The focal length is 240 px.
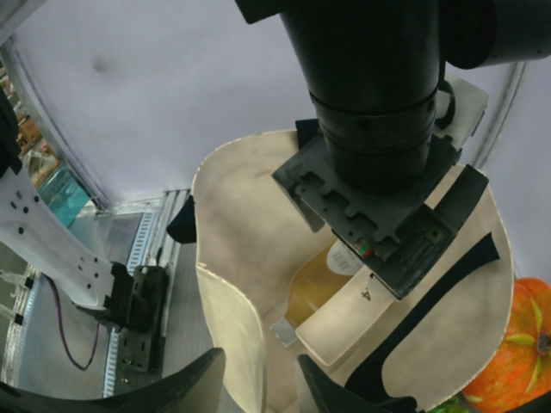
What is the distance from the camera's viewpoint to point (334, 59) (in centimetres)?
6.2

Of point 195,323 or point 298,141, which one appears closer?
point 298,141

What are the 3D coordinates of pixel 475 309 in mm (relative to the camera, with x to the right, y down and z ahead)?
(173, 89, 145)

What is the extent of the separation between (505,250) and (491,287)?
0.03 meters

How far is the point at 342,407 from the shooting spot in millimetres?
48

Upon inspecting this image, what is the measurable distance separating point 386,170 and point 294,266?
0.962 ft

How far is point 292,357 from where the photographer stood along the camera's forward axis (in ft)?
1.04

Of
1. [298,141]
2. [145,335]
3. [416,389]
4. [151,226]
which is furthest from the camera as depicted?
[151,226]

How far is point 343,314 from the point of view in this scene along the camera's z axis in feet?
0.76

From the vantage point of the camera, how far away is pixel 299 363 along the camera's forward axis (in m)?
0.09

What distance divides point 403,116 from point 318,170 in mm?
71

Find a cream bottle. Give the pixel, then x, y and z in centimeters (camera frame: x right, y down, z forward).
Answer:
[336, 327], at (6.3, 12.5, 22.4)

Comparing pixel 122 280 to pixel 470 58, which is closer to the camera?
pixel 470 58

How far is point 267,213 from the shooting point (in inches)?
12.08

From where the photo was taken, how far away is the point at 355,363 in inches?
10.13

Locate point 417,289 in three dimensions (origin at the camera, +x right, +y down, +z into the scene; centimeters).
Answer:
(18.9, 11.1, 27.3)

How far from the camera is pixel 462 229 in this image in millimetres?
206

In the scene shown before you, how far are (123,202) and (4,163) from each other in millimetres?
518
